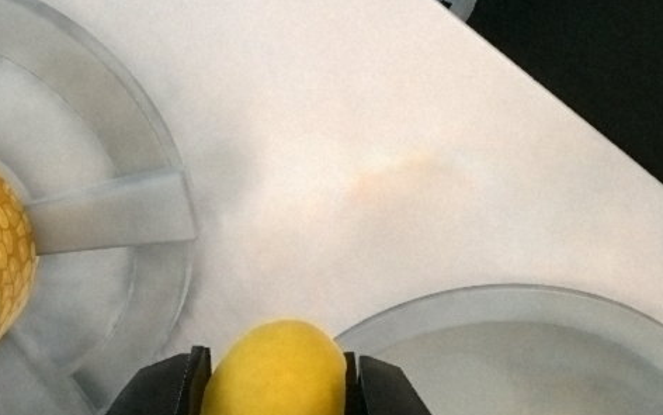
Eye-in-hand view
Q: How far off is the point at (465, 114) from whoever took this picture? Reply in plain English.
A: 7.7 inches.
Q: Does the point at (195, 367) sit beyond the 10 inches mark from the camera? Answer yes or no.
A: No.
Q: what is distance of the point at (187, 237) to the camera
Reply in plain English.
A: I'd say 7.1 inches.
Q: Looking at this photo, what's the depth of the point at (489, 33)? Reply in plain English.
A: 26.4 inches.
